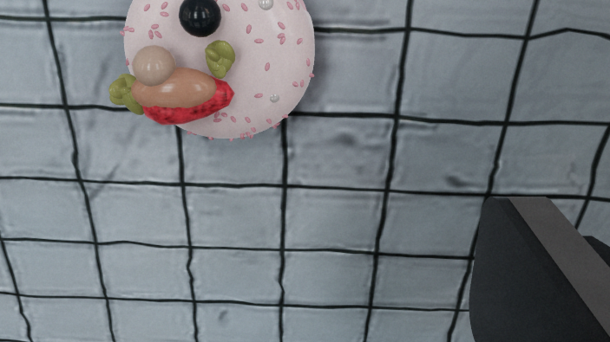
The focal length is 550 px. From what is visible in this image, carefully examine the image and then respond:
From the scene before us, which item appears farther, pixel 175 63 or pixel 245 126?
pixel 245 126

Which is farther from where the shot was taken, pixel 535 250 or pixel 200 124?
pixel 200 124

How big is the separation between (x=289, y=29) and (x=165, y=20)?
40mm

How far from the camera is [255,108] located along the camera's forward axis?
19.6 centimetres

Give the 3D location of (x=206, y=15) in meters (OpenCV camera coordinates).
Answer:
(-0.030, -0.048, 0.169)

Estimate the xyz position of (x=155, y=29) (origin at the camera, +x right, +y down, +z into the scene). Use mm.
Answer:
(-49, -47, 182)

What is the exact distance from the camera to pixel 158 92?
0.176 meters

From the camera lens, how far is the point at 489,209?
7.1cm

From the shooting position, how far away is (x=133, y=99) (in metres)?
0.181

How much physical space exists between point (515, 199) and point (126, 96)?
0.472 ft

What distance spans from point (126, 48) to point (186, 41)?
0.082 ft

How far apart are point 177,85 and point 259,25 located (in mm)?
33

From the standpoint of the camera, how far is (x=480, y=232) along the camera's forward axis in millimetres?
74

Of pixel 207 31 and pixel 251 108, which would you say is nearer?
pixel 207 31

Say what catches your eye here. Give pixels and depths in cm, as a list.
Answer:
- pink cake toy [209, 69]: 18.2 cm

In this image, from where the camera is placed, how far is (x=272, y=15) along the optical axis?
180 millimetres

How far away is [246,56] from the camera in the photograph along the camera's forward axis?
0.184m

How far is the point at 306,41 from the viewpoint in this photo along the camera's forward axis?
7.47 inches
